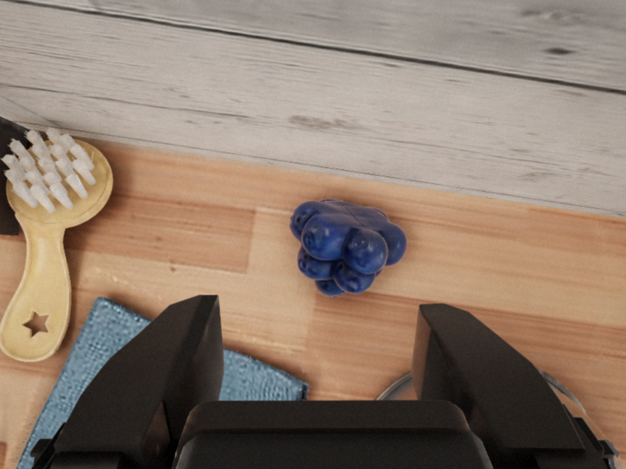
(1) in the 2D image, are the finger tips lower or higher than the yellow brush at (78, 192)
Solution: Lower.
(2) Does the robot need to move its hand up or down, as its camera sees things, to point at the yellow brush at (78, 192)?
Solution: Up.
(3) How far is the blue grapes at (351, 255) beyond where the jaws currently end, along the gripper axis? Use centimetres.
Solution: Around 5.3 cm.
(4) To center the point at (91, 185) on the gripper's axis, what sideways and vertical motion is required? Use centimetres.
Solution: Left: 9.5 cm / up: 1.7 cm.
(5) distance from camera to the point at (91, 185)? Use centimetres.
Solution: Around 18.5 cm.
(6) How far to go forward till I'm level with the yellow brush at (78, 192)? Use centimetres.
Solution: Around 7.9 cm.
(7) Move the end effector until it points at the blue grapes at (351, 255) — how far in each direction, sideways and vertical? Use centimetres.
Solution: Right: 1.1 cm / up: 0.1 cm.
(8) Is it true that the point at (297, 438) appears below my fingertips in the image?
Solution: Yes.
